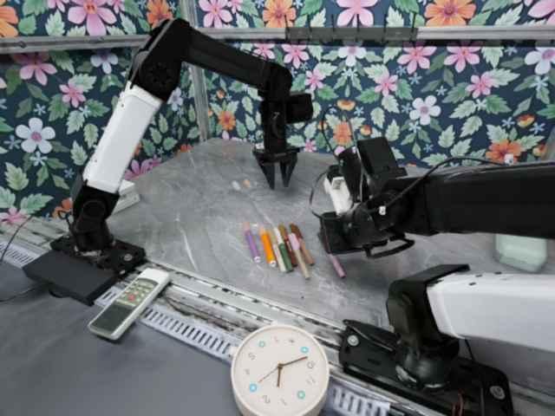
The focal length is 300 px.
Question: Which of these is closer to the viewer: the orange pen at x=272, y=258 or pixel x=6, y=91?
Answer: the orange pen at x=272, y=258

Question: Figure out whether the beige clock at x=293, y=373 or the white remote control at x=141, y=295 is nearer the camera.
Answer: the beige clock

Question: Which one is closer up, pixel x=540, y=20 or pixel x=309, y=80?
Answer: pixel x=540, y=20

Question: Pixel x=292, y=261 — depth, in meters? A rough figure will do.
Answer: 0.60 meters

